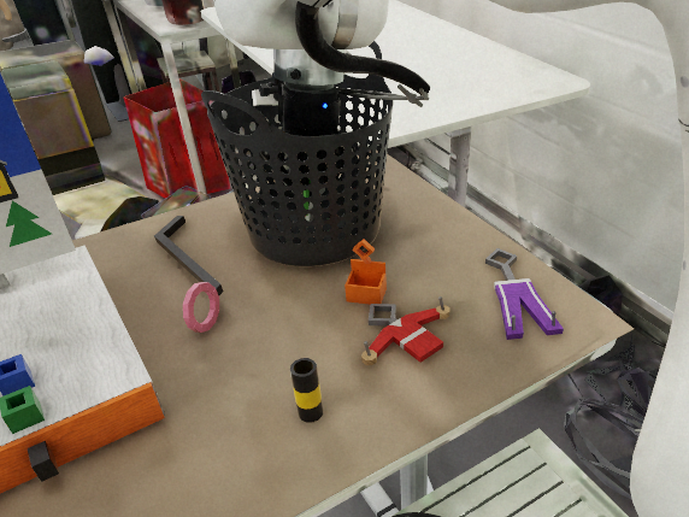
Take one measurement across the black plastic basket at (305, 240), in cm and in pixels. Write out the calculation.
True span ≈ 21.3 cm
Edge pixels: (224, 165), (383, 182)
Apparent span = √((383 - 224)² + (182 - 165)²) = 160 px
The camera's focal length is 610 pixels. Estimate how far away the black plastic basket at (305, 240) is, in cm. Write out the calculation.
Depth = focal length · true span / apparent span = 610 · 21.3 / 160 = 81.2 cm
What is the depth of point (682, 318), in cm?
34.0
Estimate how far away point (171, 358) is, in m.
0.71
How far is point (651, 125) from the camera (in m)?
1.85
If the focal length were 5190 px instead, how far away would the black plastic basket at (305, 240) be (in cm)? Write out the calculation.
Depth = focal length · true span / apparent span = 5190 · 21.3 / 160 = 690.9 cm
